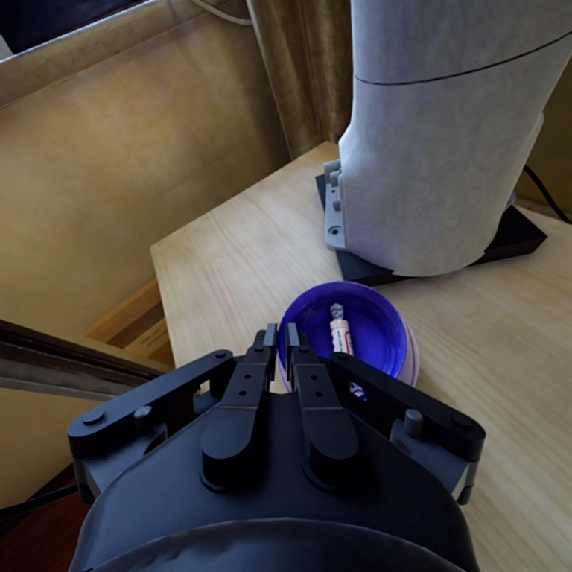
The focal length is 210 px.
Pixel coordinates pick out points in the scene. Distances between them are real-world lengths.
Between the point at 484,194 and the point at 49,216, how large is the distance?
69.3 centimetres

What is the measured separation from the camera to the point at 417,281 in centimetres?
21.7

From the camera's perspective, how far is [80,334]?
2.004 ft

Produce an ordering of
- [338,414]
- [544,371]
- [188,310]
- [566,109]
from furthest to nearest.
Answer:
[566,109] > [188,310] > [544,371] > [338,414]

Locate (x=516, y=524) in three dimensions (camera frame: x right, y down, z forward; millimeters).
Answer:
(131, 135, 122)

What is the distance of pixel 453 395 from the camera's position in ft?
0.526

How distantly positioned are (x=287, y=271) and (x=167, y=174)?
45.6 centimetres

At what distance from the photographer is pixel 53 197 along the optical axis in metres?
0.431

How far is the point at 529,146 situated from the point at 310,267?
197 mm

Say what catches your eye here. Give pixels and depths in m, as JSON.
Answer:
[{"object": "candy", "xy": [342, 340], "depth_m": 0.155}]

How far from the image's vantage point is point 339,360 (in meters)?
0.103

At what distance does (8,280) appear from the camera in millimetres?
460

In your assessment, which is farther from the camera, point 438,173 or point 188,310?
point 188,310

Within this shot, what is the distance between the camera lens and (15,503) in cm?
81.6

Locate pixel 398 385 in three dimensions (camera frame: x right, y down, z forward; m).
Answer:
(0.044, 0.039, 0.085)

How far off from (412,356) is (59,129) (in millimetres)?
640

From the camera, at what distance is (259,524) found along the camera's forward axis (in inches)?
0.92

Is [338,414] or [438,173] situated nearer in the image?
[338,414]
